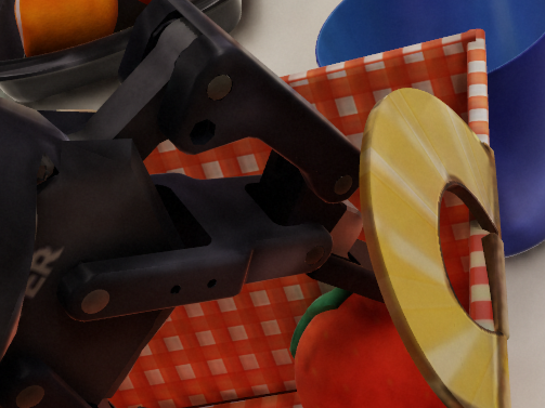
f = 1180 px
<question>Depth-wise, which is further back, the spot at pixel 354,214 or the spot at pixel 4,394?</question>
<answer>spot at pixel 354,214</answer>
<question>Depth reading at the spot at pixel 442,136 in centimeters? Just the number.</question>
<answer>24.8</answer>
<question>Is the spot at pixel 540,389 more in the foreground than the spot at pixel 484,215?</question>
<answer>no</answer>
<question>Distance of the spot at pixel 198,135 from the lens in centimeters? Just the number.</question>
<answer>23.6</answer>
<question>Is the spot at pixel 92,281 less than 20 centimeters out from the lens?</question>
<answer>no</answer>
